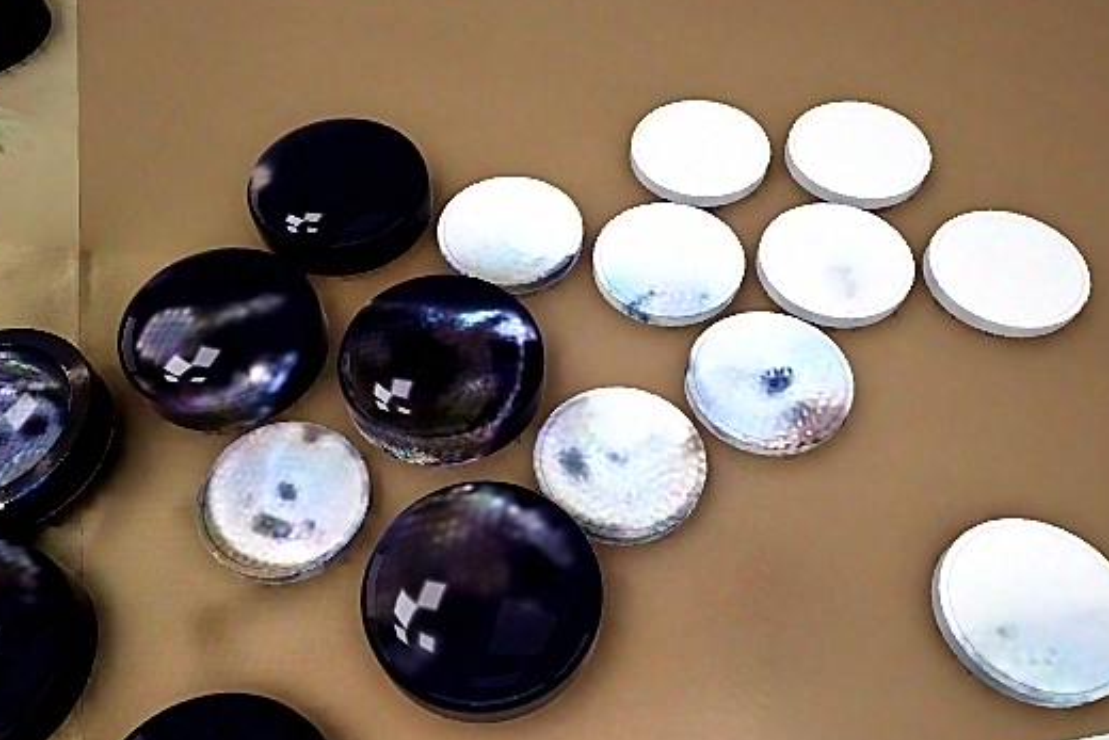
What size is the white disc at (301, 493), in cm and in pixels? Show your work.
True size ≈ 4.9 cm
Endpoints: (204, 542), (364, 462)
Size in pixels = sqrt((364 - 204)^2 + (542 - 462)^2) = 179 px
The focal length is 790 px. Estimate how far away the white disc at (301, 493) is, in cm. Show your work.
Distance = focal length * true size / size in pixels = 790 * 4.9 / 179 = 21.6 cm
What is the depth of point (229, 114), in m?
0.313
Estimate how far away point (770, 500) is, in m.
0.229
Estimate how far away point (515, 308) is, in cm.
24.1
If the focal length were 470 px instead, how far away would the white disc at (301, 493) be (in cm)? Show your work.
Distance = focal length * true size / size in pixels = 470 * 4.9 / 179 = 12.9 cm
